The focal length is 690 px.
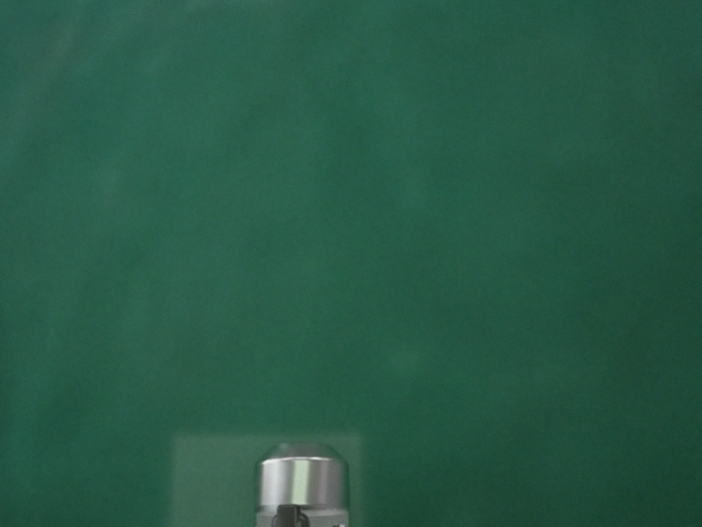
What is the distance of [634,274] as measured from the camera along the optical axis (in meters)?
0.179

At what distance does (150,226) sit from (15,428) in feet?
0.194

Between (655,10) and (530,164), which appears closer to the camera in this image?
(530,164)

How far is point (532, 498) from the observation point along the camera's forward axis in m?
0.155

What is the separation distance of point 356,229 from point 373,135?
1.13 inches

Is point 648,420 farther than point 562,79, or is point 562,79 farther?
point 562,79

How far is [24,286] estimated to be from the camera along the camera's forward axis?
6.59 inches

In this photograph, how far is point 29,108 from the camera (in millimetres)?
189

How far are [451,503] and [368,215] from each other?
75 mm

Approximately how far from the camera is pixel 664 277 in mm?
179

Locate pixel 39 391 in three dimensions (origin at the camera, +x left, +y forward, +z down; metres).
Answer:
(0.074, 0.157, 0.030)

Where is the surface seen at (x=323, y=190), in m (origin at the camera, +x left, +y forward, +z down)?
(0.007, 0.184, -0.019)

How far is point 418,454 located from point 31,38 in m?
0.158

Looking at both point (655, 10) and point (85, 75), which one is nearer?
point (85, 75)

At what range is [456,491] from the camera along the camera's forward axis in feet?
0.505

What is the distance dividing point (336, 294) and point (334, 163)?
38 millimetres

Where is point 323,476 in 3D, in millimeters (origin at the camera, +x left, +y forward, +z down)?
(4, 103, 33)

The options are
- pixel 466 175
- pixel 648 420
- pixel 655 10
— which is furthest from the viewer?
pixel 655 10

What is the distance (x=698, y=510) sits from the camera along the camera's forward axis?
0.156m

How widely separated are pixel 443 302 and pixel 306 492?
8.1 centimetres

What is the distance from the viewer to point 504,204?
185 mm

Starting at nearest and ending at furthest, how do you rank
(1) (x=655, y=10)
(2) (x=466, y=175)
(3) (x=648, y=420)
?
(3) (x=648, y=420) < (2) (x=466, y=175) < (1) (x=655, y=10)

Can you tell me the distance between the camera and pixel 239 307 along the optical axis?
0.169 m
